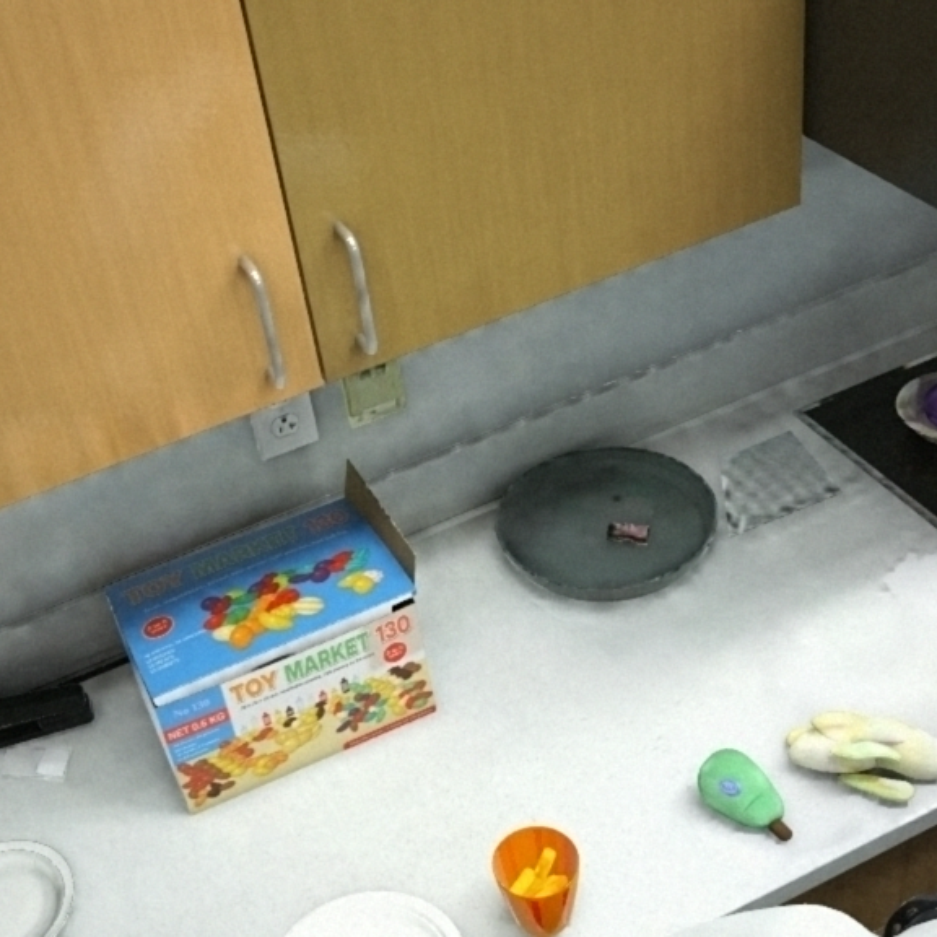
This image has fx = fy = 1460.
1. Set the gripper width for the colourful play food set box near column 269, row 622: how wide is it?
about 0.29m
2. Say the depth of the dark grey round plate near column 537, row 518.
about 1.78m
